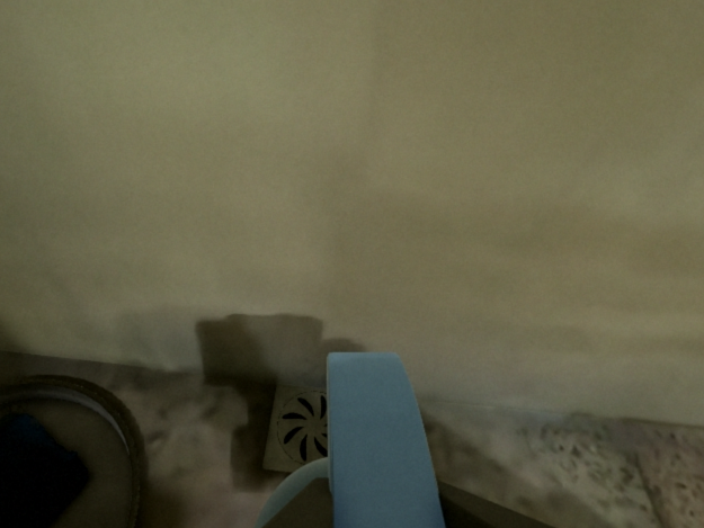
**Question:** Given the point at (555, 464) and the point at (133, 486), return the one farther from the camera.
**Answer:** point at (555, 464)

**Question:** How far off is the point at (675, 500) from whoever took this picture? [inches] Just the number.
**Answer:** 16.8

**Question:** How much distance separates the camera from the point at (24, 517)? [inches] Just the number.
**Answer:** 12.7

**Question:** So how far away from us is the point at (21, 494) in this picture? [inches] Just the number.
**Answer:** 13.1

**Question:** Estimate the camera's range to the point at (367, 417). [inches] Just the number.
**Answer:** 2.5

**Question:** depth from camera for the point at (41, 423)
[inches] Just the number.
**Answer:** 15.0

